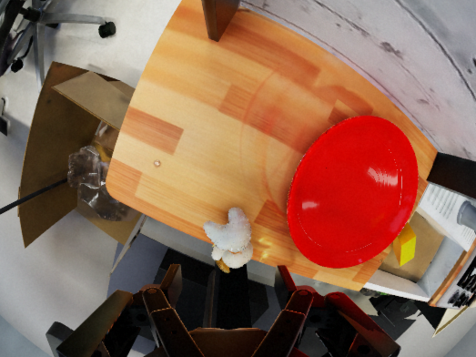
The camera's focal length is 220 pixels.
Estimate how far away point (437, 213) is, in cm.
23.8
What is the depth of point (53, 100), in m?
0.430
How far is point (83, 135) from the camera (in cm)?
68.6
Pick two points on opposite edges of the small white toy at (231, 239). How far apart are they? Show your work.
Physical span ≈ 4.3 cm
Edge pixels: (213, 249), (251, 229)
Apparent span = √((251 - 213)² + (249 - 229)²) = 43 px
